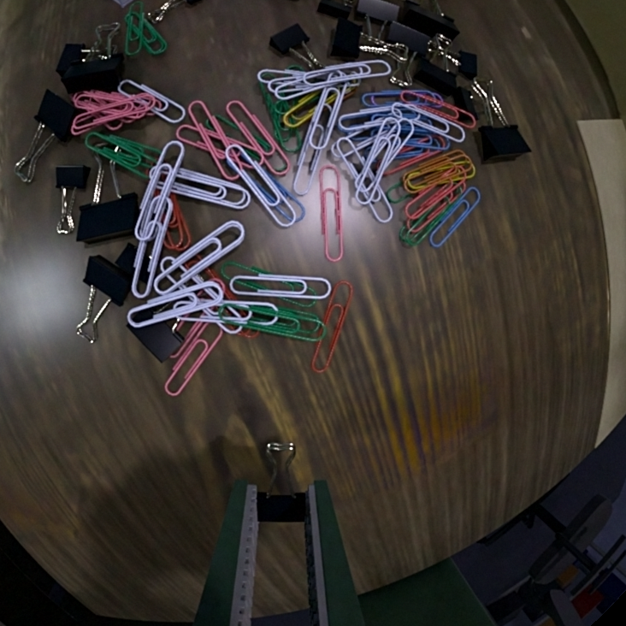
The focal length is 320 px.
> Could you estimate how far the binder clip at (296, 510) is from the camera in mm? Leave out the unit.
101
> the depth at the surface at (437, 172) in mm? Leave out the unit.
150
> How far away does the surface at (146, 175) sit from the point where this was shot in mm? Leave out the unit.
126
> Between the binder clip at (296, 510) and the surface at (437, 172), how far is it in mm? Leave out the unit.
172
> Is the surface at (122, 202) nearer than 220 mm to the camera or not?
Yes
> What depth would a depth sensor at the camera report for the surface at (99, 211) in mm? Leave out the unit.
120
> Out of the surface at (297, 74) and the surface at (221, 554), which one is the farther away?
surface at (297, 74)
